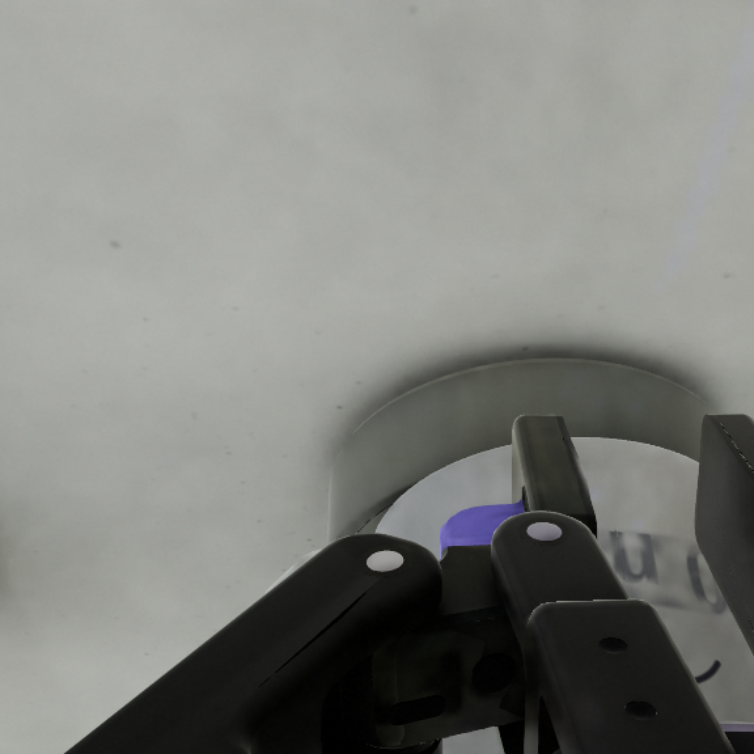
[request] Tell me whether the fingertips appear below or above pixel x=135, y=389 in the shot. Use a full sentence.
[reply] The fingertips appear below pixel x=135, y=389 in the shot.
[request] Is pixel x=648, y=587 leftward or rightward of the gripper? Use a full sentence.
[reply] In the photo, pixel x=648, y=587 is found to the right of the gripper.
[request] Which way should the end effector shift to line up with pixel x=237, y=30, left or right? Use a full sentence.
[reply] With respect to the fingers, pixel x=237, y=30 is located on the left.
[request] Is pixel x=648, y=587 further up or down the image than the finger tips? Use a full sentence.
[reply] Pixel x=648, y=587 is further down in the image.
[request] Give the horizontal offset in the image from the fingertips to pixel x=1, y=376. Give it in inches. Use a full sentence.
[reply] To line the gripper up with pixel x=1, y=376, it needs to move 5.1 inches to the left.
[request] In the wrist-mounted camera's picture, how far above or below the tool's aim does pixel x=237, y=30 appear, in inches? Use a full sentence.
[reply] In the wrist camera image, the vertical offset of pixel x=237, y=30 from the gripper's pointing line is 2.5 inches up.
